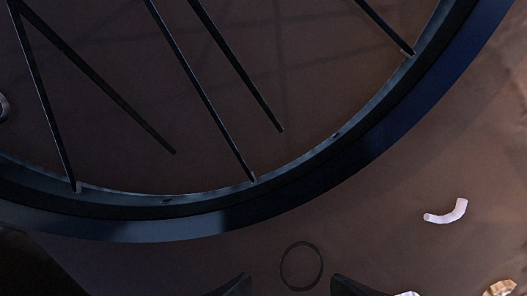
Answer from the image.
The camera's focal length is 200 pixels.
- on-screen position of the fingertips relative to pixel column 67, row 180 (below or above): below
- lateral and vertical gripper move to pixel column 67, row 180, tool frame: 4.4 in to the left, then 2.0 in up
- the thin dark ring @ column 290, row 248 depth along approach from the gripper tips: 0.3 in
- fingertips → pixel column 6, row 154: 6.1 in
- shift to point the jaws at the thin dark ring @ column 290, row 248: 0.0 in to the right, then 0.4 in up
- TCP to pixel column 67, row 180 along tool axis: 0.4 in
